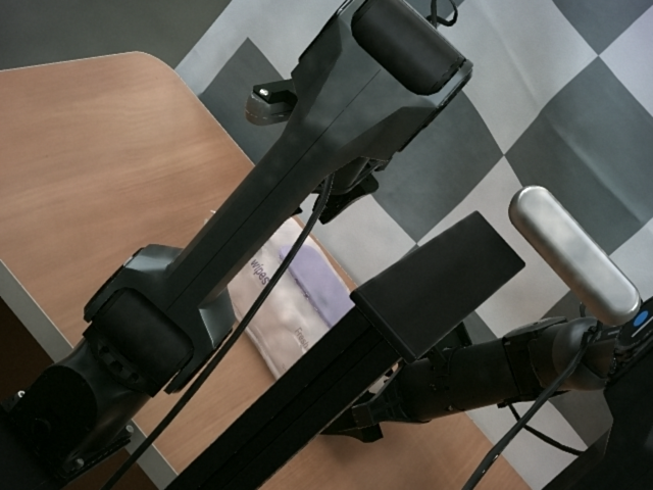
From the viewpoint of this photo, point x=147, y=454 is one thousand eighty-two millimetres away.
A straight line from point x=288, y=102 to point x=622, y=375 would be four hundred fifty-eight millimetres long.
Point x=22, y=148 lies at roughly one thousand two hundred thirty-three millimetres from the camera.
Of point x=89, y=43 and point x=288, y=102, the camera is closer to point x=288, y=102.
The Euclidean distance from point x=115, y=424 to point x=327, y=379 measures four hundred seventy-two millimetres.
Seen from the camera, point x=115, y=424 lies at a depth of one thousand six millimetres.
